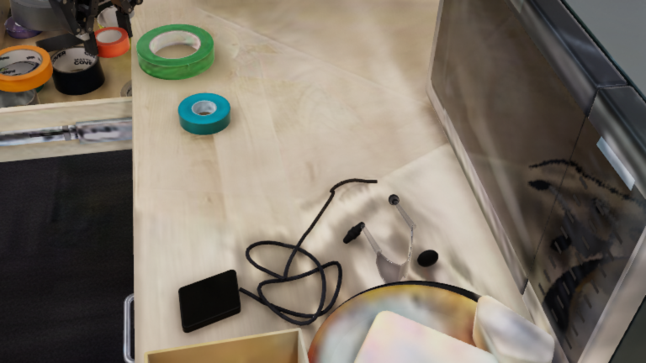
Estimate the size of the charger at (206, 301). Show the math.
True span ≈ 6.6 cm
Opposite edges: (180, 311), (238, 290)
Span in the image = sqrt((238 - 180)^2 + (311 - 290)^2) = 62 px
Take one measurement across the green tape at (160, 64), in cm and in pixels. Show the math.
True span ≈ 11.5 cm
Opposite edges: (137, 52), (214, 52)
Span in the image = 214 - 137 = 77 px
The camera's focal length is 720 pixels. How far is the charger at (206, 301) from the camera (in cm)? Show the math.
Depth = focal length * true span / span in the image = 720 * 6.6 / 62 = 76.6 cm
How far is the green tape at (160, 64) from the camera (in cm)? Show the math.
Depth = focal length * true span / span in the image = 720 * 11.5 / 77 = 107.5 cm
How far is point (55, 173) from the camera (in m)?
2.209
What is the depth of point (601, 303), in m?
0.614
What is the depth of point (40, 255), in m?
1.968
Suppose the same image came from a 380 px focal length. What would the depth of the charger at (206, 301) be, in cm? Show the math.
Depth = focal length * true span / span in the image = 380 * 6.6 / 62 = 40.5 cm
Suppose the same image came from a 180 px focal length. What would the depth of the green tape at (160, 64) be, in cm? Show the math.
Depth = focal length * true span / span in the image = 180 * 11.5 / 77 = 26.9 cm
